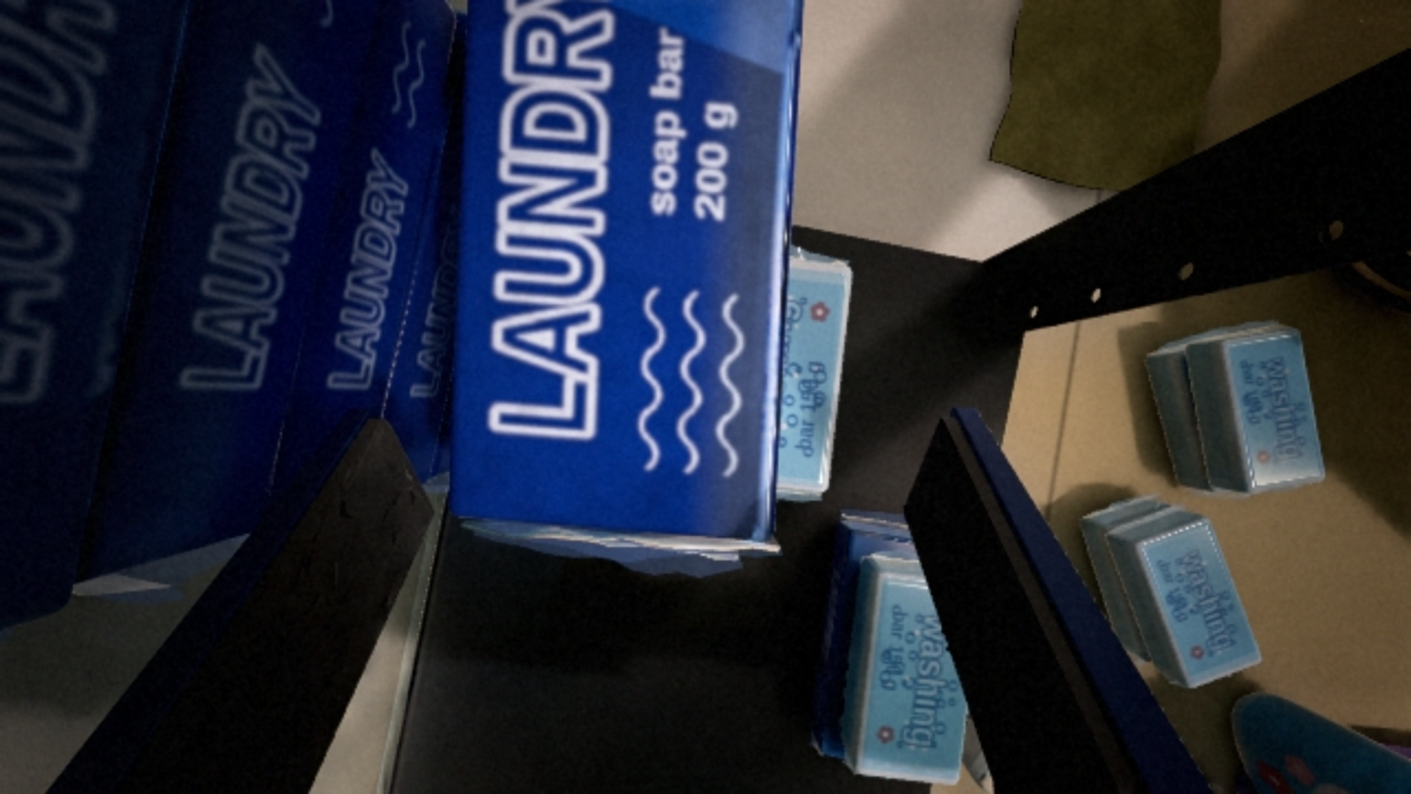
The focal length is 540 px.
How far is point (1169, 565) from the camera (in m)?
0.331
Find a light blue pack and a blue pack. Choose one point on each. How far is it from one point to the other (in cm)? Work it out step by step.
Light blue pack: at (1262, 371), depth ~ 33.2 cm
Blue pack: at (563, 151), depth ~ 9.9 cm
Gap across the image ~ 36.7 cm
Depth gap = 33.2 - 9.9 = 23.3 cm
Straight-line distance = sqrt(gap across the image**2 + depth gap**2) = sqrt(36.7**2 + 23.3**2) = 43.5 cm
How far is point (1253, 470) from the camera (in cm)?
33.1
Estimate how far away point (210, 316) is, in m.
0.077
